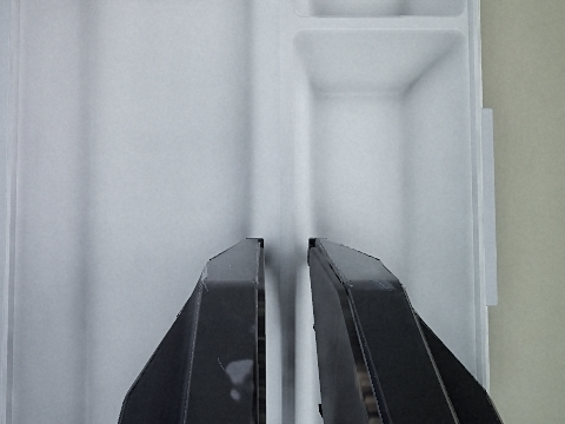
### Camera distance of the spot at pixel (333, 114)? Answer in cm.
Somewhere near 10.9cm.

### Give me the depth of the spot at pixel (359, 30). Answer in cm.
It's about 9.3cm away.

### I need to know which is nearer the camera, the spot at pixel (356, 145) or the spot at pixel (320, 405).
The spot at pixel (320, 405).

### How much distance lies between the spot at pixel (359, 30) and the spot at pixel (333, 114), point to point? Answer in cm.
Close to 2.1cm.

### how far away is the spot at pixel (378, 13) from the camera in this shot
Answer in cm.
The spot at pixel (378, 13) sits about 11.1cm away.

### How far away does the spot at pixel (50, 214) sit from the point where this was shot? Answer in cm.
Roughly 9.5cm from the viewpoint.

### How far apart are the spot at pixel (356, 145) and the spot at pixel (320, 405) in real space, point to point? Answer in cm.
About 5.3cm apart.

